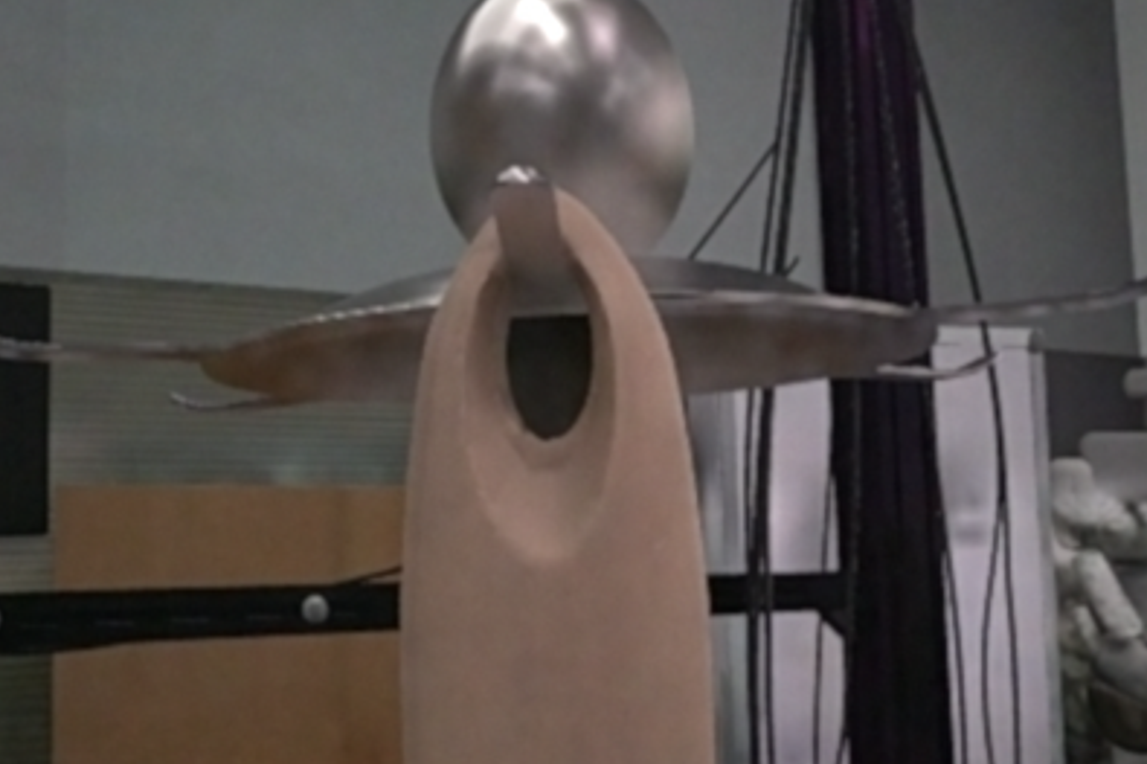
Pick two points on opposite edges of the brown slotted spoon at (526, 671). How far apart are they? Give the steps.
Real span ≈ 2.3 cm
Edge pixels: (401, 671), (710, 671)
Apparent span = 710 - 401 = 309 px
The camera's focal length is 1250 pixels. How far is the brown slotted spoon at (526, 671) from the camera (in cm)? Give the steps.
Distance = focal length × real span / apparent span = 1250 × 2.3 / 309 = 9.3 cm
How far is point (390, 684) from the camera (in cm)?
175.4
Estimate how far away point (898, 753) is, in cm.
126.3
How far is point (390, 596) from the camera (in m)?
1.071
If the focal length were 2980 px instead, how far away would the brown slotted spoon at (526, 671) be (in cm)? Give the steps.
Distance = focal length × real span / apparent span = 2980 × 2.3 / 309 = 22.2 cm
